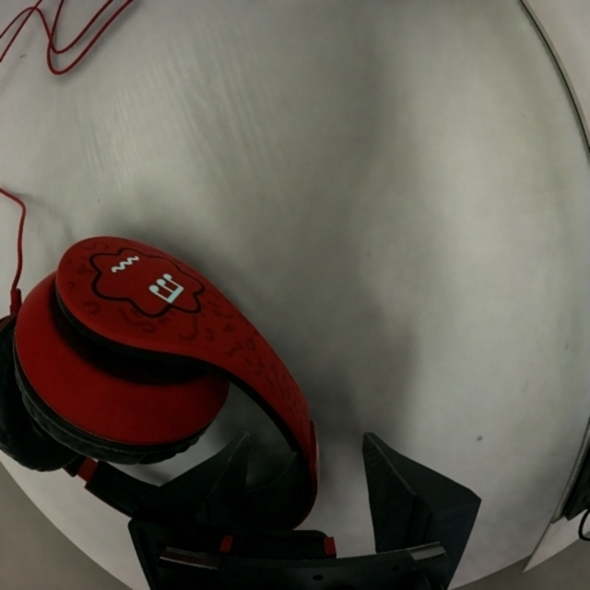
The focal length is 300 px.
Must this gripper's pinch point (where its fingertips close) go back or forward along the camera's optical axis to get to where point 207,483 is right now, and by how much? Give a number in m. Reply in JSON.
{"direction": "back", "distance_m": 0.057}

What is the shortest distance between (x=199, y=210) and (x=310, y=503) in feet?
0.49

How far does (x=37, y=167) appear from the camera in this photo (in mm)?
127

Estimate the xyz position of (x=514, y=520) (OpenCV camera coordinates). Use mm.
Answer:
(232, 238, 184)

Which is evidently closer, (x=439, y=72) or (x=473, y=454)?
(x=439, y=72)

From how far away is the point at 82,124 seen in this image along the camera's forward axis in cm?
12.0

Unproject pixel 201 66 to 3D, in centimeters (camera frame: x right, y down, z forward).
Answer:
(-4.7, -11.4, 11.2)

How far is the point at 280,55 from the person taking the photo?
109 mm

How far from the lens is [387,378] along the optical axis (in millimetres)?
146

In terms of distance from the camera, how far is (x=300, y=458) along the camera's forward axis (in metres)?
0.11

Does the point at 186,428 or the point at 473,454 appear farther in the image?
the point at 473,454

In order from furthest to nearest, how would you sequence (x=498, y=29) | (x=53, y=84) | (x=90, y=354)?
(x=53, y=84)
(x=498, y=29)
(x=90, y=354)

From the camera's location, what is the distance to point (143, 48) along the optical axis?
108mm

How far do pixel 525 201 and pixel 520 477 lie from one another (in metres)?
0.22

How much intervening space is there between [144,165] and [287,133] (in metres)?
0.07

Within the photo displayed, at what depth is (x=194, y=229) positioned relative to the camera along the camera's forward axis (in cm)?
13.3

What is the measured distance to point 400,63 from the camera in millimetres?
106

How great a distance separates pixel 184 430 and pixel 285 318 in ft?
0.24

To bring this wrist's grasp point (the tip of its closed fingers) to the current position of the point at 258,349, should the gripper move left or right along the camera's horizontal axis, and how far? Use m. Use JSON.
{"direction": "left", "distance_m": 0.019}

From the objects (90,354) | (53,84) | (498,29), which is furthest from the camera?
(53,84)

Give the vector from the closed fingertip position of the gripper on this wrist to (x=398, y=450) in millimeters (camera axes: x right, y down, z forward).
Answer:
(59, 8, 15)

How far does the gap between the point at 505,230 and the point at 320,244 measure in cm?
9.8

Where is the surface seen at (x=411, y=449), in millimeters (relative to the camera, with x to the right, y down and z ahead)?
(73, 97, 158)

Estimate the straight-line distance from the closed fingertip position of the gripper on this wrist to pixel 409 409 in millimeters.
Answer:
64

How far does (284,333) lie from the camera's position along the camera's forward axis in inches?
5.62

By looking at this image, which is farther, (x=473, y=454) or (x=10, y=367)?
(x=473, y=454)

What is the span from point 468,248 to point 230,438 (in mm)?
170
